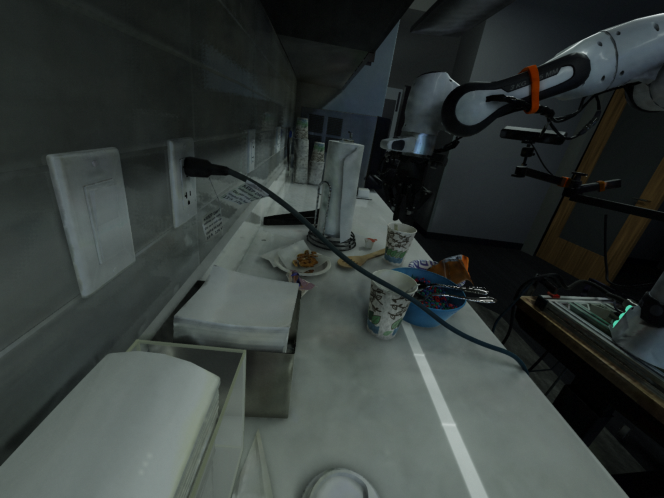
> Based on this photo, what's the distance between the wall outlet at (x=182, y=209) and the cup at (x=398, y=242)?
59 centimetres.
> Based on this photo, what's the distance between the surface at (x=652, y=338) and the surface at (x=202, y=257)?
101 centimetres.
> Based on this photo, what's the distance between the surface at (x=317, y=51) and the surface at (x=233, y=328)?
114 centimetres.
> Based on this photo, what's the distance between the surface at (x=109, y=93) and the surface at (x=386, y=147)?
56 centimetres.
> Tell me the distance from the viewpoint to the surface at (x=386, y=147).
69 centimetres.
